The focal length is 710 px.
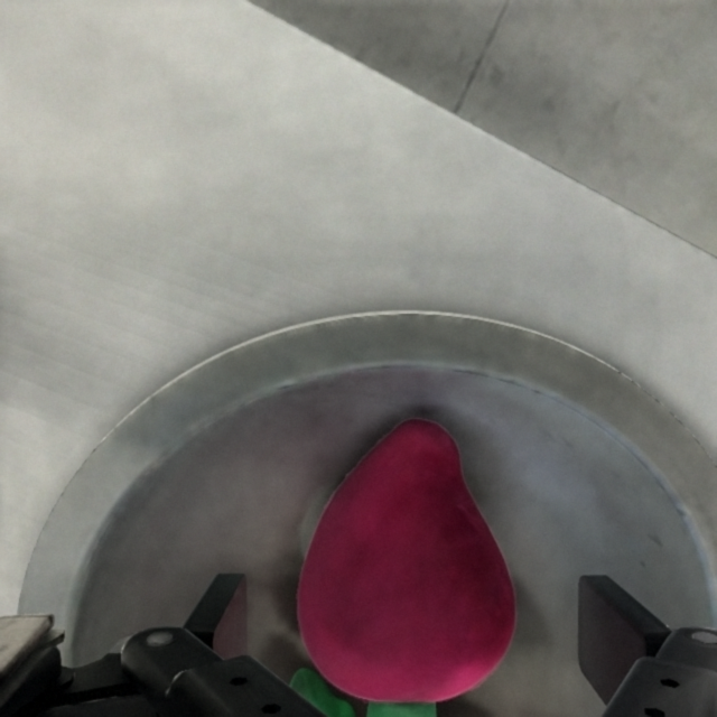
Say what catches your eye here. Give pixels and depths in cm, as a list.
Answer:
- pink radish plush [410,549]: 16.9 cm

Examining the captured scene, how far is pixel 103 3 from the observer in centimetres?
12.5

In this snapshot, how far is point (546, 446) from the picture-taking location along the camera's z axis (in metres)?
0.186

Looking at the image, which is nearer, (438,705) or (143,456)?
(143,456)

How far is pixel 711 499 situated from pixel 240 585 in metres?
0.101

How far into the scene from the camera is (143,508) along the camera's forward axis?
168 millimetres

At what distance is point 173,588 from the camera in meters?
0.193

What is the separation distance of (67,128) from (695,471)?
0.140 meters

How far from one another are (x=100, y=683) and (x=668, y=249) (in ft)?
0.419

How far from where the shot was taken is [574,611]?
0.201 meters

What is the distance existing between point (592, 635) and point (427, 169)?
0.343 feet

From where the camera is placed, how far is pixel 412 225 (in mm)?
136

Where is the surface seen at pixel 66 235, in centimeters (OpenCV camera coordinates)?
(-5.5, -2.3, 13.4)

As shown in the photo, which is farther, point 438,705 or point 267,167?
point 438,705

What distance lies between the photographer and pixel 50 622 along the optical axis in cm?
11.4

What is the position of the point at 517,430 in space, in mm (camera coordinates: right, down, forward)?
(42, 19, 188)

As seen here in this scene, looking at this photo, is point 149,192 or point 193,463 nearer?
point 149,192

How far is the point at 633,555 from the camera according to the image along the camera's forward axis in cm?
18.2
